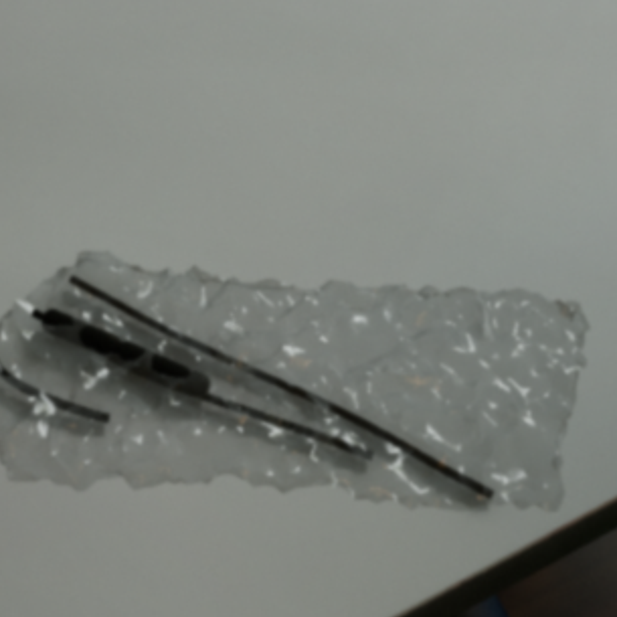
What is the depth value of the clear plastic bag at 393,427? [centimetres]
37 cm
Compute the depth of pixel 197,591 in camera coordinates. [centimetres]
35 cm
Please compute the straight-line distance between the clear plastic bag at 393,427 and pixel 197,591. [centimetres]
8 cm
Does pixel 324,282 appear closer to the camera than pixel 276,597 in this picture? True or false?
False
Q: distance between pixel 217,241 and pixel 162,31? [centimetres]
10 cm
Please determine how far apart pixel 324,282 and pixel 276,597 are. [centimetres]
11 cm
